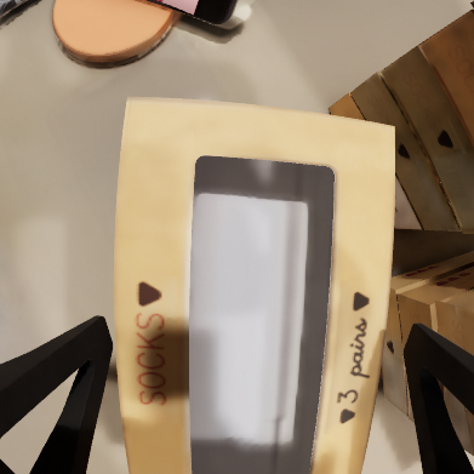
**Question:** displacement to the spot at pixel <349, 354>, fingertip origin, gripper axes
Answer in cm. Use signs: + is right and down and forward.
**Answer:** [+3.4, +1.8, +1.0]

